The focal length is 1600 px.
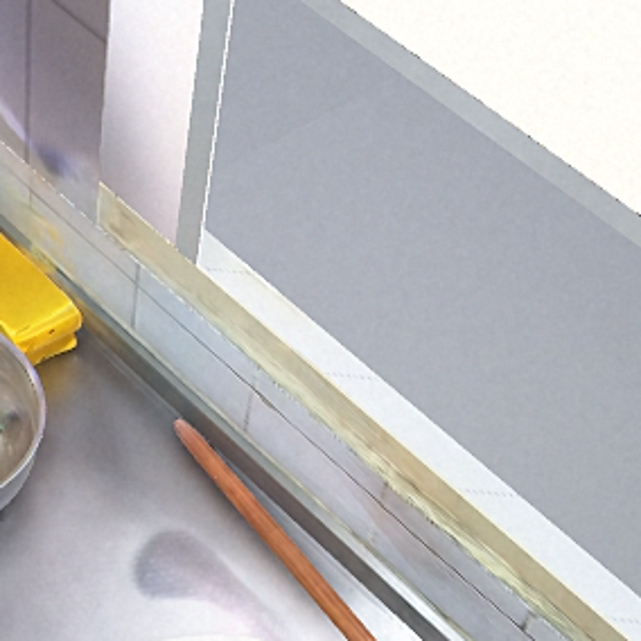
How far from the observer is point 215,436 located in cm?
184.7

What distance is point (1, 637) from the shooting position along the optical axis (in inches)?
64.59

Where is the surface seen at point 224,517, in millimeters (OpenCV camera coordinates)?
(-107, 222, 1793)

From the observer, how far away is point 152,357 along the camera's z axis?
188.9 cm

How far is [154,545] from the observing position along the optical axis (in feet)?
5.749

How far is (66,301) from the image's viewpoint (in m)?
1.891

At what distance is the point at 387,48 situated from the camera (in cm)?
137.4

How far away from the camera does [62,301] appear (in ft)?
6.199

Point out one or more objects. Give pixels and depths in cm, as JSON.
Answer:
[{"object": "long brown wooden rolling pin", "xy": [357, 637], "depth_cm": 168.6}]

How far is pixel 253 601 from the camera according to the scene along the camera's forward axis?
172.2 cm
